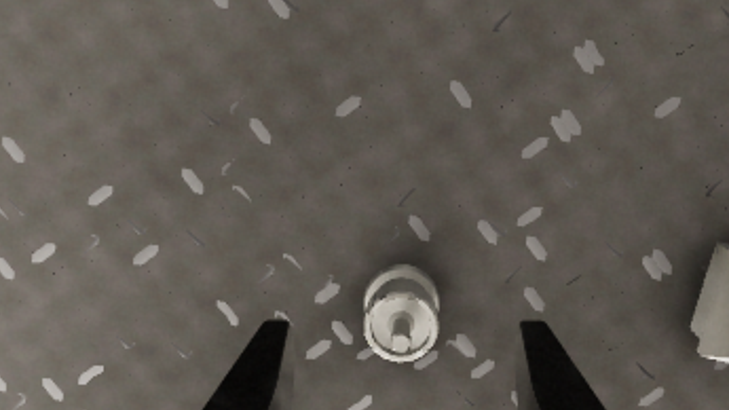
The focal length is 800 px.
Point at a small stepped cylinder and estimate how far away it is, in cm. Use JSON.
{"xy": [406, 330], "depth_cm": 14.0}
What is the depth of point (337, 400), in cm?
16.3
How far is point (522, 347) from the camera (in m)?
0.120
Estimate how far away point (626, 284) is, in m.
0.159
